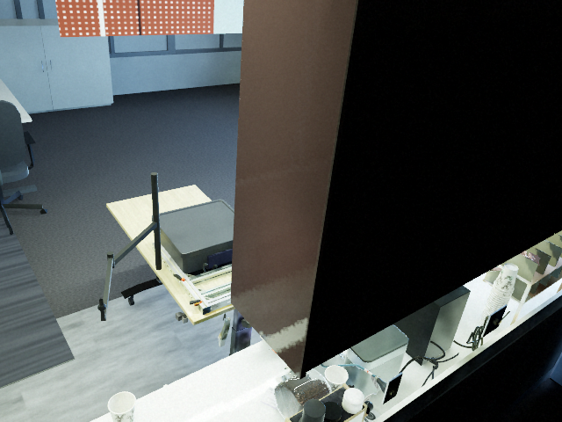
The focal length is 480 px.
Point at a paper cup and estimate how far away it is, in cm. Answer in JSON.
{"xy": [126, 407], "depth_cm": 167.1}
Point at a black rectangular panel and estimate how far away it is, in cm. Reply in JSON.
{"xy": [497, 316], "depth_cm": 192.6}
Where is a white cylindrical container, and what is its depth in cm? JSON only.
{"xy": [353, 406], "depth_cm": 155.3}
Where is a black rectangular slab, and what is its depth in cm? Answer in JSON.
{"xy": [393, 384], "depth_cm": 157.5}
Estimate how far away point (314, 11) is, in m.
0.831
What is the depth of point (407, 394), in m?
1.907
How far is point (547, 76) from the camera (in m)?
1.259
